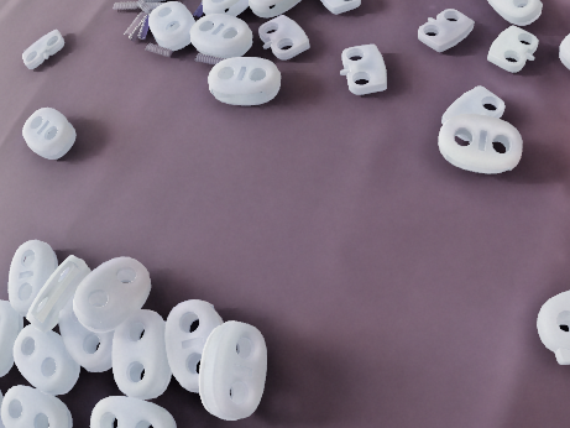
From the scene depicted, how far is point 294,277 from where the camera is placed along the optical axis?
0.428ft

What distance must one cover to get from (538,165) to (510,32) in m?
0.05

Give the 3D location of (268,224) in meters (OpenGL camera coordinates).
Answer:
(-0.004, -0.003, -0.138)

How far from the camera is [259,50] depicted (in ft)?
0.55

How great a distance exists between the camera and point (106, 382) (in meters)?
0.13

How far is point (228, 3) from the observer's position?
0.17 m

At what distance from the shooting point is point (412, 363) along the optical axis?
0.12m

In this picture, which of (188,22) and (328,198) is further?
(188,22)

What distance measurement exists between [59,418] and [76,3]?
17.1 centimetres

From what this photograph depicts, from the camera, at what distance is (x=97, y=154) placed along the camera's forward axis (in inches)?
6.40

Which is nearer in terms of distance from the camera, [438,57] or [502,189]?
[502,189]

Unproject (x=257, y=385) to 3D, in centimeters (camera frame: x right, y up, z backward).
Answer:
(-0.7, -3.8, -11.4)

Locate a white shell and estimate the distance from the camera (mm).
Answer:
(68, 278), 140 mm

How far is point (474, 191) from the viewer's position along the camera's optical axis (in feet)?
0.43

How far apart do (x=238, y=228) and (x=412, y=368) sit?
0.192ft

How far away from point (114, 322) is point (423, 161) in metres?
0.09

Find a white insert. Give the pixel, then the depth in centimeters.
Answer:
(506, 46), 14.8 centimeters

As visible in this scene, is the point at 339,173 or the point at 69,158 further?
the point at 69,158

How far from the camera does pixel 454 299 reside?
0.393ft
